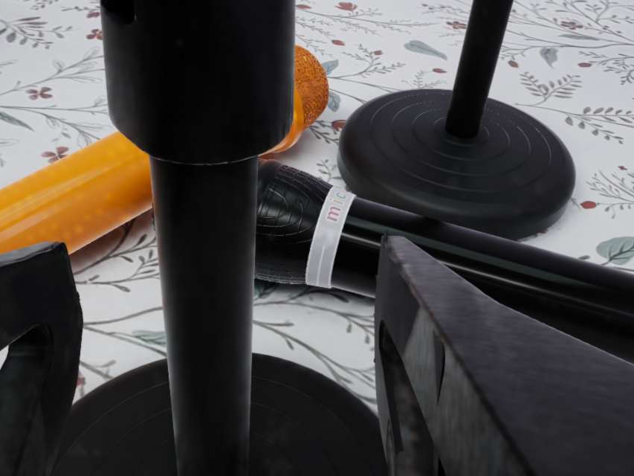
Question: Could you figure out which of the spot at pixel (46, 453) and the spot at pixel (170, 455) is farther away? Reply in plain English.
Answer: When the spot at pixel (46, 453) and the spot at pixel (170, 455) are compared by camera distance, the farther is the spot at pixel (170, 455).

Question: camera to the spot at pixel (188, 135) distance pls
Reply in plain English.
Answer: The picture puts the spot at pixel (188, 135) at a depth of 8 centimetres.

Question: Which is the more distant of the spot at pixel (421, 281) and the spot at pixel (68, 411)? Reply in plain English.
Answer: Comparing how far the spot at pixel (421, 281) and the spot at pixel (68, 411) are from the camera, the farther is the spot at pixel (68, 411).

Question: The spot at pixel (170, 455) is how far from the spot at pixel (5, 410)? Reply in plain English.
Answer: The distance of the spot at pixel (5, 410) from the spot at pixel (170, 455) is about 9 centimetres.

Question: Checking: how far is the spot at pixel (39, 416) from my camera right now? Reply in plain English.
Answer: The depth of the spot at pixel (39, 416) is 9 centimetres.

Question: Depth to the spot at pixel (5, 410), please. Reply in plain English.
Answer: The distance between the lens and the spot at pixel (5, 410) is 9 centimetres.

